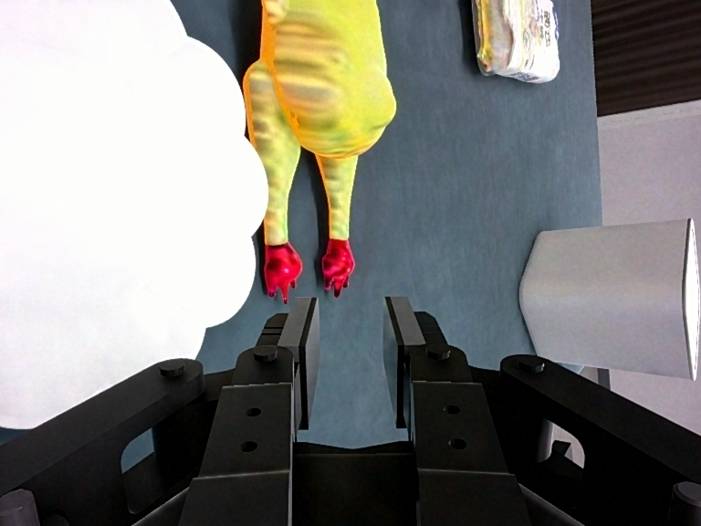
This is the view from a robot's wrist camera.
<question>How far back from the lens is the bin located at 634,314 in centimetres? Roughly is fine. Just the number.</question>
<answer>52</answer>
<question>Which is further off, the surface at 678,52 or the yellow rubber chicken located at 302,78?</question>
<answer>surface at 678,52</answer>
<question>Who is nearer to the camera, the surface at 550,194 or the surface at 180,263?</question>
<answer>surface at 180,263</answer>
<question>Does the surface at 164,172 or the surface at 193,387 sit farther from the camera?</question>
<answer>surface at 164,172</answer>
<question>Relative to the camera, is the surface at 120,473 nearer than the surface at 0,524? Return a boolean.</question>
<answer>False</answer>
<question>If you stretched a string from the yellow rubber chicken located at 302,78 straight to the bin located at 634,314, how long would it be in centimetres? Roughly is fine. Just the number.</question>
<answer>43</answer>
